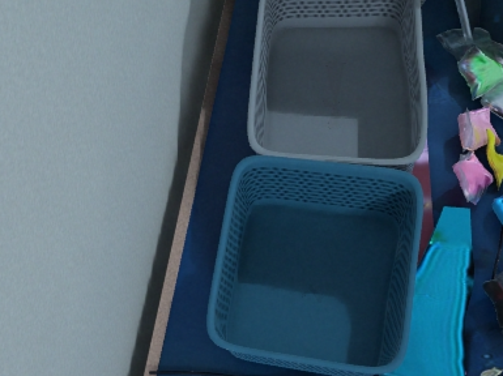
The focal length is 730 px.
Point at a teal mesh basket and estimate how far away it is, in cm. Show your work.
Location: (339, 290)
Edges: (302, 370), (328, 162)
Apparent size = sqrt((328 - 302)^2 + (370 - 162)^2) = 210 px
Physical size ≈ 22.4 cm
Distance = focal length * physical size / apparent size = 730 * 22.4 / 210 = 77.9 cm
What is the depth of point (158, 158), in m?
0.90
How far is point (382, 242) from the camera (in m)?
0.86
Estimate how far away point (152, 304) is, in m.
0.99
